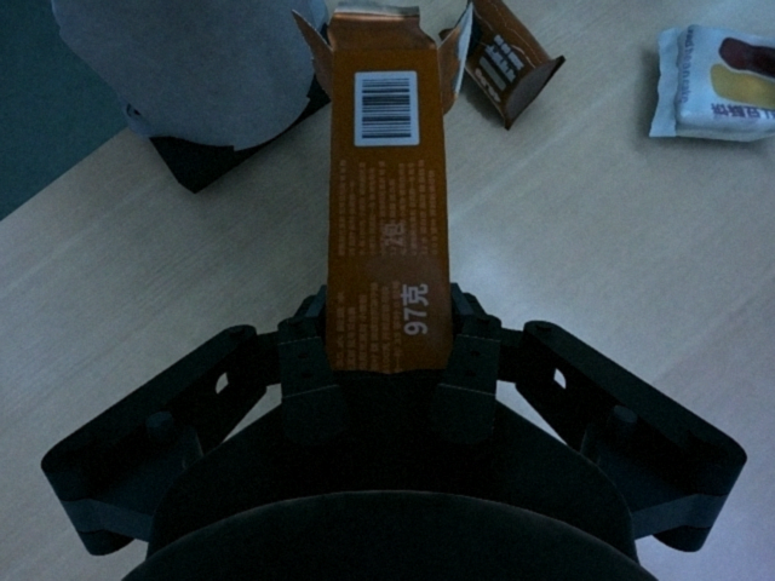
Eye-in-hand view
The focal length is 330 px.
Work out how far left or right the white packaged snack cake at (706, 84) is from the claw. Use cm. Roughly is fine. Number only. Use signs: + is right. Answer: +23
How far away along the pointing direction is the white packaged snack cake at (706, 84) from the gripper fingertips in cm? Roughly is fine. Number only. Answer: 14
From the camera's perspective on the wrist, up or down to point at the white packaged snack cake at (706, 84)? Answer: up
